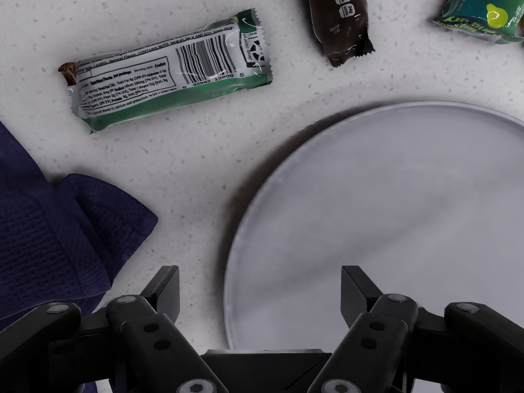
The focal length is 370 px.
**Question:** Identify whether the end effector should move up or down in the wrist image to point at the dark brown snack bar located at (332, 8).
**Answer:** up

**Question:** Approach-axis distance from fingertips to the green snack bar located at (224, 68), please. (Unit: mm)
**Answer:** 67

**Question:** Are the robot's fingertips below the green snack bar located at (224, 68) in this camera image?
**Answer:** Yes

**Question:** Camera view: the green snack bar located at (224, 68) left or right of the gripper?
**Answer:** left

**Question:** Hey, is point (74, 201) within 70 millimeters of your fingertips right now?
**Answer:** No

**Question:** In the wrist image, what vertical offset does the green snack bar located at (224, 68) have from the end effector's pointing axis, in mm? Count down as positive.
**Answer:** -108

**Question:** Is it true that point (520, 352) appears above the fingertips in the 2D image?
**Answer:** No

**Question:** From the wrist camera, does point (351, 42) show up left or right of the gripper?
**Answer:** right

